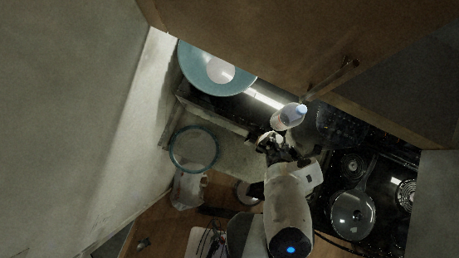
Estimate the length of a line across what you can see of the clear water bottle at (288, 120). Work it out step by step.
Real size ≈ 7.2 cm
Opposite edges: (281, 108), (292, 127)
Size in pixels = √((292 - 281)² + (127 - 108)²) = 22 px
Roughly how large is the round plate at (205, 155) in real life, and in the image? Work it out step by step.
Real size ≈ 25.5 cm
Opposite edges: (176, 166), (211, 131)
Size in pixels = √((211 - 176)² + (166 - 131)²) = 49 px
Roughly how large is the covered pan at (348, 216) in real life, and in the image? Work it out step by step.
Real size ≈ 27.3 cm
Opposite edges: (353, 188), (353, 241)
Size in pixels = 241 - 188 = 53 px
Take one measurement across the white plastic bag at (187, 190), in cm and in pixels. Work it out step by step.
Real size ≈ 27.3 cm
Opposite edges: (173, 188), (204, 194)
Size in pixels = √((204 - 173)² + (194 - 188)²) = 32 px
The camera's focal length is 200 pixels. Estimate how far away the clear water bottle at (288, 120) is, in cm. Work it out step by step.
Depth = focal length · real size / size in pixels = 200 · 7.2 / 22 = 65.5 cm
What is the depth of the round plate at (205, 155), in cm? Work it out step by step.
Depth = focal length · real size / size in pixels = 200 · 25.5 / 49 = 104.1 cm
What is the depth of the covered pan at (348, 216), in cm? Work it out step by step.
Depth = focal length · real size / size in pixels = 200 · 27.3 / 53 = 103.0 cm
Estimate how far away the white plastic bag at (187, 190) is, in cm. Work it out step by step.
Depth = focal length · real size / size in pixels = 200 · 27.3 / 32 = 170.6 cm
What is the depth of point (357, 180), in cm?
114.3
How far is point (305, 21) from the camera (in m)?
0.288
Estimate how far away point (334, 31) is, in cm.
28.5
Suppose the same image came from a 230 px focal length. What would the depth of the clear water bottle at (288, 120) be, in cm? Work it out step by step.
Depth = focal length · real size / size in pixels = 230 · 7.2 / 22 = 75.3 cm
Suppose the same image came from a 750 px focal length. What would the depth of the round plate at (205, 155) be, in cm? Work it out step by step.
Depth = focal length · real size / size in pixels = 750 · 25.5 / 49 = 390.3 cm
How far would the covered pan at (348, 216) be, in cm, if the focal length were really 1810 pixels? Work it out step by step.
Depth = focal length · real size / size in pixels = 1810 · 27.3 / 53 = 932.3 cm
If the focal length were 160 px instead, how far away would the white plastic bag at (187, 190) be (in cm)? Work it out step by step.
Depth = focal length · real size / size in pixels = 160 · 27.3 / 32 = 136.5 cm
